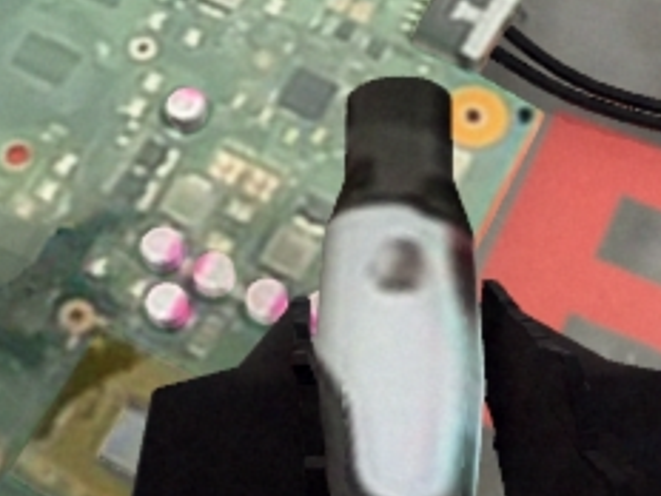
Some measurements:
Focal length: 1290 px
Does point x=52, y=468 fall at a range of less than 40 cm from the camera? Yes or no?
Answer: Yes
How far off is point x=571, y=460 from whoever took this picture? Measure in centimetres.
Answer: 8.8
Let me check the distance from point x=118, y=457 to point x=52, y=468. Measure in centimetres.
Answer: 0.9
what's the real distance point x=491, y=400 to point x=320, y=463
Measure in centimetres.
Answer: 4.0
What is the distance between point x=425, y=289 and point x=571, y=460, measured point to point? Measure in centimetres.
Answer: 3.5
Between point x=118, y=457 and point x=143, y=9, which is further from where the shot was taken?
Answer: point x=143, y=9
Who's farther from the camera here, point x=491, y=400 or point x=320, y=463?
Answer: point x=491, y=400
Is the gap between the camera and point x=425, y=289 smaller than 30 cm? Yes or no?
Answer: Yes
